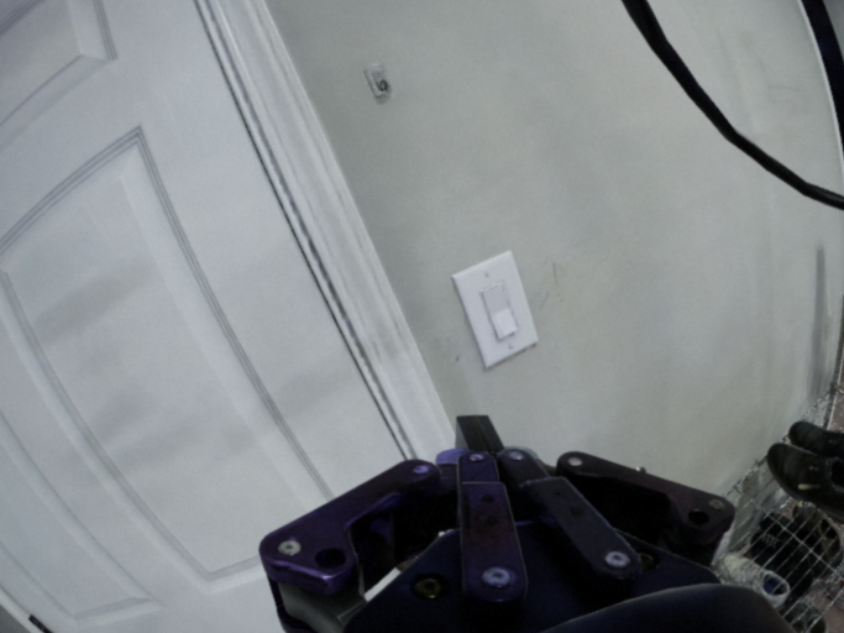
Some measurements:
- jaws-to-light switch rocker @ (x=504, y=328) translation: 0.098 m right, then 0.002 m up, then 0.308 m forward.
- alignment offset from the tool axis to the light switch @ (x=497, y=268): 0.085 m right, then 0.073 m up.
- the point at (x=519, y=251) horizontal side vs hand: Right.
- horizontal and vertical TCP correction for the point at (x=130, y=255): 0.329 m left, then 0.105 m up.
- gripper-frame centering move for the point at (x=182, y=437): 0.302 m left, then 0.120 m down.
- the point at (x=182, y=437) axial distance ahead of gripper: 0.260 m.
